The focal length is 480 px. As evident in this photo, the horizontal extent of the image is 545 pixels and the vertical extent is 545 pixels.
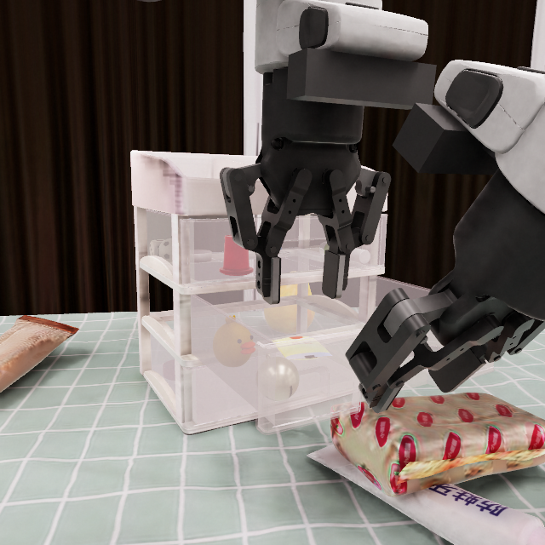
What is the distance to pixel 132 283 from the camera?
90.7 cm

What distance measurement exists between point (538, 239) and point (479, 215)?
3.2 centimetres

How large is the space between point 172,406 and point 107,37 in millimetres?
671

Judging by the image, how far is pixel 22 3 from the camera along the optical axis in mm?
774

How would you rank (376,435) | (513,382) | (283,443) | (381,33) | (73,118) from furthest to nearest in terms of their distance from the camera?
(73,118) → (513,382) → (283,443) → (376,435) → (381,33)

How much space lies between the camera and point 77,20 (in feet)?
2.629

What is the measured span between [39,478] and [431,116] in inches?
13.86

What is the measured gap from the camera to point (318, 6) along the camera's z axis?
0.279m

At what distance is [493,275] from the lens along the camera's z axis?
22.4cm

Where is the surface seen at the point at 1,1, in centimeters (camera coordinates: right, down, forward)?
(-43.0, -43.0, 76.6)

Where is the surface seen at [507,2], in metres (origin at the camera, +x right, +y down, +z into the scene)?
(0.414, -0.476, 0.851)

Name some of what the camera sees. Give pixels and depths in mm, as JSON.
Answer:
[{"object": "white toothpaste tube", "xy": [448, 506], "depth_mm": 296}, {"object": "brown snack packet", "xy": [31, 341], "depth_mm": 519}]

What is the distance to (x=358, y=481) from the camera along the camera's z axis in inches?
13.51

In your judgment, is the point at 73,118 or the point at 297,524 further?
the point at 73,118

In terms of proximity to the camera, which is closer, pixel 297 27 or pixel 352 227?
pixel 297 27

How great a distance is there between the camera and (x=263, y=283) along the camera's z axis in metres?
0.370

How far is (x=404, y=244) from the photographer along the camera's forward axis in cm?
93.9

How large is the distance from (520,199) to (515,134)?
1.09 inches
